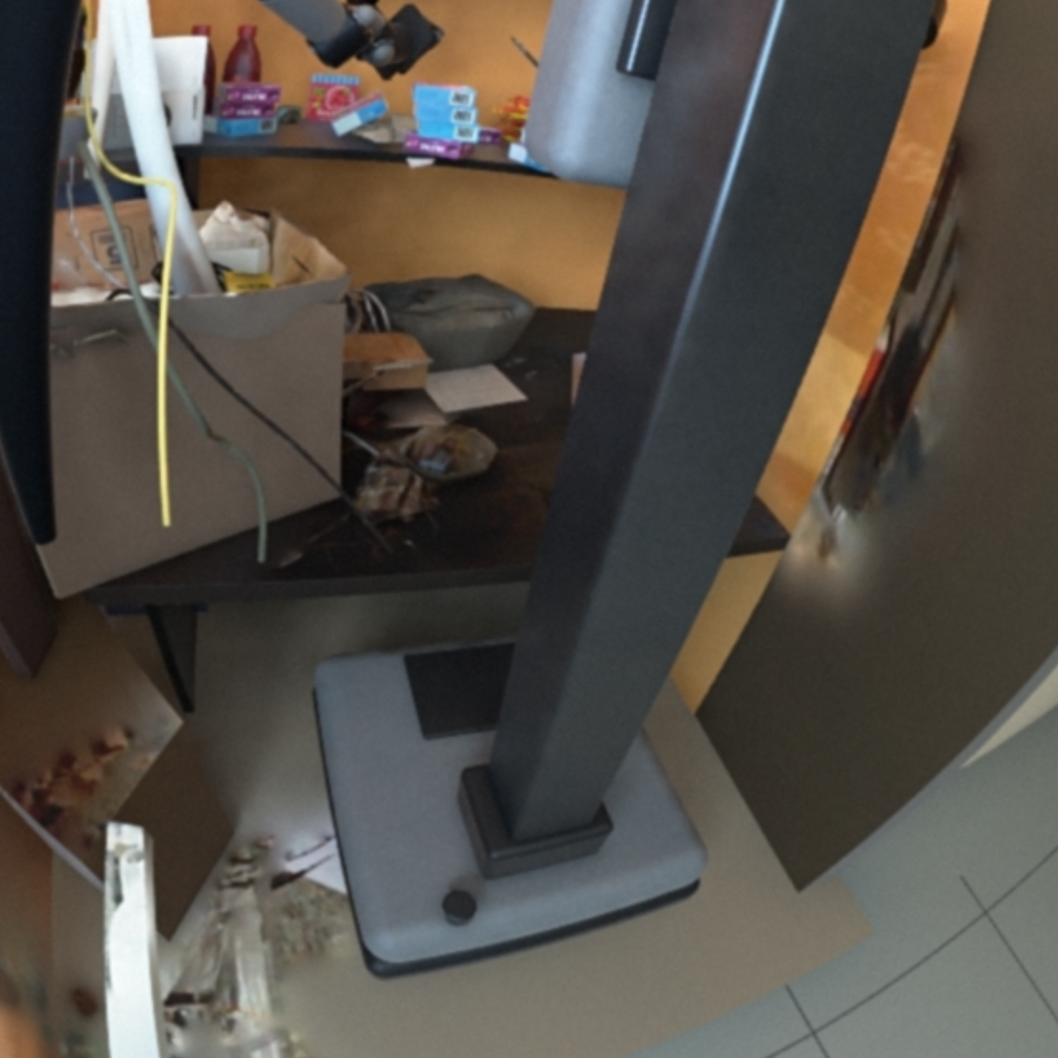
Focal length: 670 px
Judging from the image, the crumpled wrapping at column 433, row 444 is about 5.0 inches long.
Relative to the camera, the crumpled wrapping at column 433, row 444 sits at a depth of 34.2 inches.
